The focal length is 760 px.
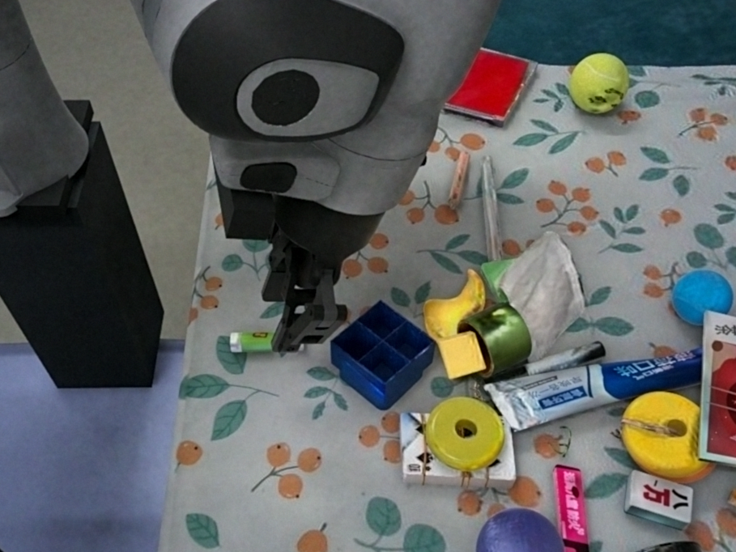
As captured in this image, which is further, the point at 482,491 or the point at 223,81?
the point at 482,491

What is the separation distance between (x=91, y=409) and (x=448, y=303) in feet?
2.077

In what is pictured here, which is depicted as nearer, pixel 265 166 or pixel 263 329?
pixel 265 166

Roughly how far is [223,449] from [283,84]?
0.386 meters

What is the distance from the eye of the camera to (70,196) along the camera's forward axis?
825 millimetres

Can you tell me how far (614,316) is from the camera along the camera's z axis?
2.416ft

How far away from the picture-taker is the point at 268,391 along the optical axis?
0.676 metres

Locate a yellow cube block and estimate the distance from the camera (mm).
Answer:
(458,351), 659 mm

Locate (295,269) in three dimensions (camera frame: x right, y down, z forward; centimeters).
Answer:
(-5.1, -0.4, 52.9)

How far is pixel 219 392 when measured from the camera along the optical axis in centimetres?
67.4

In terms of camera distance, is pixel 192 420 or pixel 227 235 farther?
pixel 192 420

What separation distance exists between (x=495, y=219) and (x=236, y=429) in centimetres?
34.4

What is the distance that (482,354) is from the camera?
0.700m

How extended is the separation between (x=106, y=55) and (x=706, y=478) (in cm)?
202.0

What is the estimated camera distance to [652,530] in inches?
23.75

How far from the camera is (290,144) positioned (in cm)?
43.5

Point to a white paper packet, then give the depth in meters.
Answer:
(548,280), 0.736 meters

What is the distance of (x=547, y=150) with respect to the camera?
0.882 meters

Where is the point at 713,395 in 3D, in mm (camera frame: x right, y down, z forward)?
(291, 101, 635)
